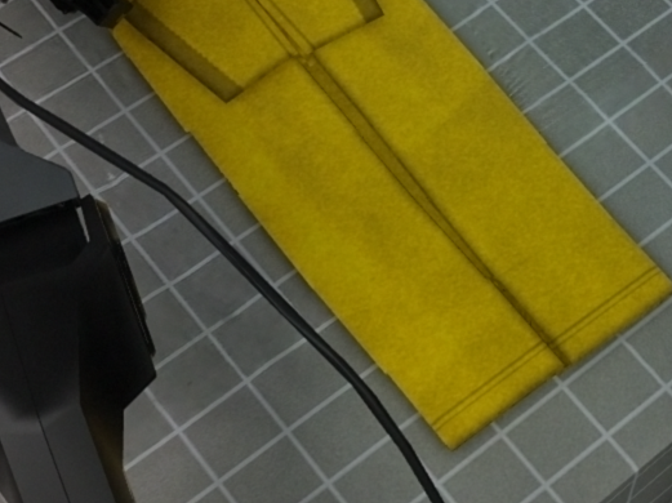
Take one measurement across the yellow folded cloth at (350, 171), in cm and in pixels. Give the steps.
Actual size ≈ 17.9 cm
Edge pixels: (272, 238), (478, 63)
Size in pixels = √((478 − 272)² + (238 − 63)²) = 270 px
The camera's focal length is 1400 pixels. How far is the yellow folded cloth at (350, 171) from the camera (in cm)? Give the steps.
Depth = focal length × actual size / size in pixels = 1400 × 17.9 / 270 = 92.8 cm
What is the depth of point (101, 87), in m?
0.897
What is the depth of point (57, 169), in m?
0.570
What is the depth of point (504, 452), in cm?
80.2
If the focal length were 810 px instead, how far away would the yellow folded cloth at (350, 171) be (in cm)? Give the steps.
Depth = focal length × actual size / size in pixels = 810 × 17.9 / 270 = 53.7 cm
